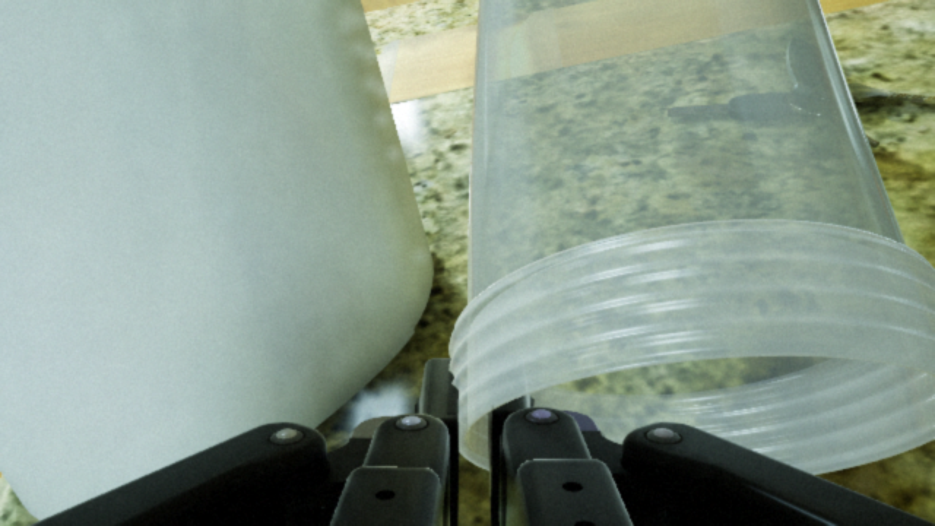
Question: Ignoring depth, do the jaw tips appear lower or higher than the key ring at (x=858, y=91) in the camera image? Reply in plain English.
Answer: In the camera image, the jaw tips appear lower than the key ring at (x=858, y=91).

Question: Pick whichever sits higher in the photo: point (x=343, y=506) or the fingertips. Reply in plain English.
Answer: The fingertips are higher in the photo.

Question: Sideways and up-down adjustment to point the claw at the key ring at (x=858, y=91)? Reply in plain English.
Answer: The planar move that aligns the end effector with the key ring at (x=858, y=91) is 173 millimetres right and 67 millimetres up.

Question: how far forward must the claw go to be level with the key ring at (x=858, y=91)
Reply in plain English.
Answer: The axial distance from the jaws to the key ring at (x=858, y=91) is 193 millimetres.

